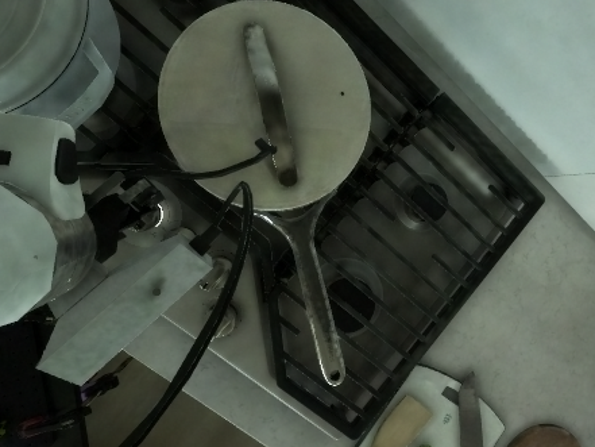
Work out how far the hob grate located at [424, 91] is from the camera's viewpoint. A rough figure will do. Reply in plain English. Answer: Looking through the camera, the hob grate located at [424, 91] is about 44 centimeters away.
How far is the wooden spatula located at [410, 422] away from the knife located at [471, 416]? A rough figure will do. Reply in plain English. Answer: The estimated distance from the knife located at [471, 416] to the wooden spatula located at [410, 422] is 11 centimeters.
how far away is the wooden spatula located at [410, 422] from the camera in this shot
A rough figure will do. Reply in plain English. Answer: The image puts the wooden spatula located at [410, 422] at a depth of 51 centimeters.
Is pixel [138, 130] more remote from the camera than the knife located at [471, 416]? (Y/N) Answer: N
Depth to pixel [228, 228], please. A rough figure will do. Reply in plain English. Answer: In this image, the depth of pixel [228, 228] is roughly 48 centimeters.
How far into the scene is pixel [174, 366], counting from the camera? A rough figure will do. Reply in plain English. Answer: Pixel [174, 366] sits 51 centimeters from the camera.
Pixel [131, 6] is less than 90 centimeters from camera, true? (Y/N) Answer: Y
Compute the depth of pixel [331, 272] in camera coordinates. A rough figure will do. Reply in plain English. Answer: The distance between the lens and pixel [331, 272] is 51 centimeters.
